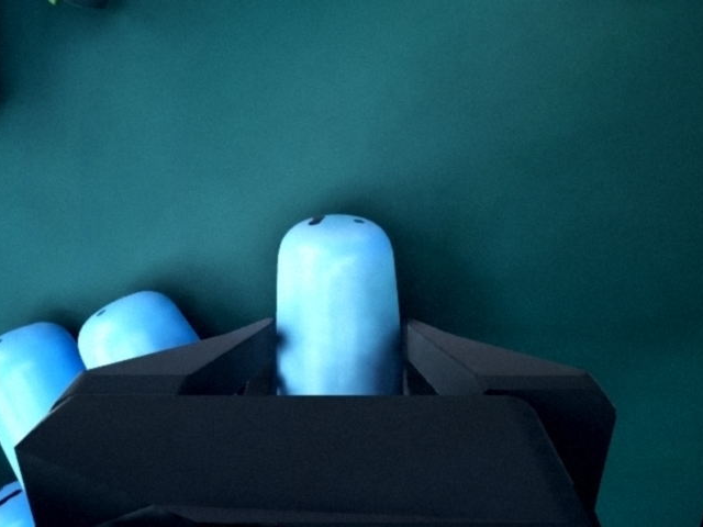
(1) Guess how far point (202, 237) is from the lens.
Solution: approx. 16.6 cm
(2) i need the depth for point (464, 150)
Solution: approx. 14.3 cm
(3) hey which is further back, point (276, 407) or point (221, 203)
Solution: point (221, 203)
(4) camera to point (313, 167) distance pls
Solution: approx. 15.2 cm
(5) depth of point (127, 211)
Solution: approx. 16.7 cm
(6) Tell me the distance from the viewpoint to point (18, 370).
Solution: approx. 16.1 cm
